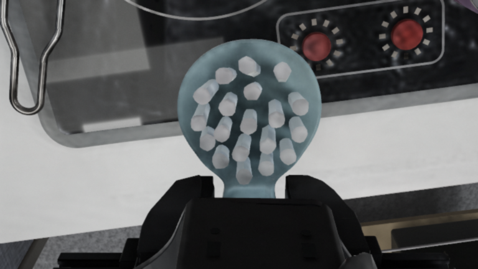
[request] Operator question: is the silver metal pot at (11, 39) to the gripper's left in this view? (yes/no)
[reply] Yes.
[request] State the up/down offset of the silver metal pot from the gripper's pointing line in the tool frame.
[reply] Around 4.4 cm up, I think.
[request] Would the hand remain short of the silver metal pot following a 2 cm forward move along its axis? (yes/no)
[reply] Yes.
